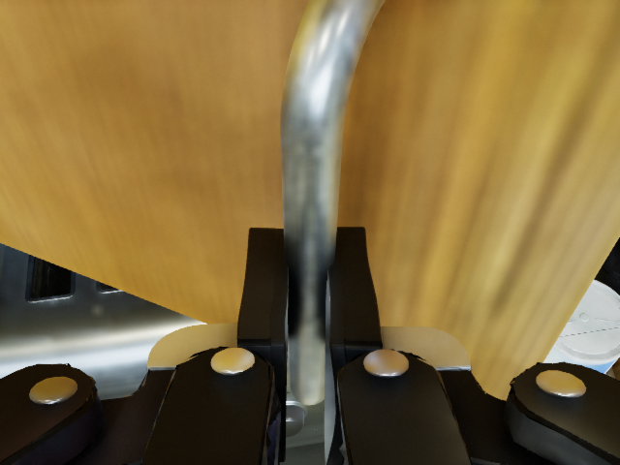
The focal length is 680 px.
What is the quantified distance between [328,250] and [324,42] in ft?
0.113

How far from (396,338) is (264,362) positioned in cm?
2.2

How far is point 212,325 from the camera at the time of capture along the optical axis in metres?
0.096

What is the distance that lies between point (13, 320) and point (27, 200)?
0.351 metres

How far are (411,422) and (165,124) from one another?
99mm

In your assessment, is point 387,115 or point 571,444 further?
point 387,115

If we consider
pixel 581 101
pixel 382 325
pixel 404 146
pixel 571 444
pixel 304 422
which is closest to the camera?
pixel 571 444

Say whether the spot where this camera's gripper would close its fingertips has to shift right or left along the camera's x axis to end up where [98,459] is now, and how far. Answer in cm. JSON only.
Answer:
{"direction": "left", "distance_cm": 2.3}

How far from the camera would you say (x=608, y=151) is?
10.9cm

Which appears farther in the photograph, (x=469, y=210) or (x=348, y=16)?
(x=469, y=210)

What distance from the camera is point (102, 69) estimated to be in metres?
0.144

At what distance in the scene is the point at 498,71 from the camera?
0.347 ft

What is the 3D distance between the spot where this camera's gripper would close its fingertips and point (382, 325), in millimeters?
58

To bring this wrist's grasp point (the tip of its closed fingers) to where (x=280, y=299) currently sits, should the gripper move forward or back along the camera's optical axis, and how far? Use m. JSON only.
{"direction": "back", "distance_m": 0.028}

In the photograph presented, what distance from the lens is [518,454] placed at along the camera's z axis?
0.243 feet

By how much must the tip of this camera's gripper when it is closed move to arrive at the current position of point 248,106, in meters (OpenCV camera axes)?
(-0.012, -0.033, 0.010)

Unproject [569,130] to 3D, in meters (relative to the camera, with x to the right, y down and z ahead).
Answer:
(0.041, -0.016, 0.109)

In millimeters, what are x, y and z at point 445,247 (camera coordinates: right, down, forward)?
(28, 3, 143)

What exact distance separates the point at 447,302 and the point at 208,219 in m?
0.062

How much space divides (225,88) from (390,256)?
0.171 feet

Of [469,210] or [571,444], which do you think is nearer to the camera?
[571,444]

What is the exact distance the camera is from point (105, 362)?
1.689 feet

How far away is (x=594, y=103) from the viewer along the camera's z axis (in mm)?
103

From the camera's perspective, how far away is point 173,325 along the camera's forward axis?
0.521m

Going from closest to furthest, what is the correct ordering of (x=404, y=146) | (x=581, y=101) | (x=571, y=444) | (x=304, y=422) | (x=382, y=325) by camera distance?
(x=571, y=444) → (x=581, y=101) → (x=404, y=146) → (x=382, y=325) → (x=304, y=422)

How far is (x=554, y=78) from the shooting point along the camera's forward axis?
0.337 feet

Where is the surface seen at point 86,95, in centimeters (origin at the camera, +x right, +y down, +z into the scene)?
(-5.1, -3.1, 15.4)
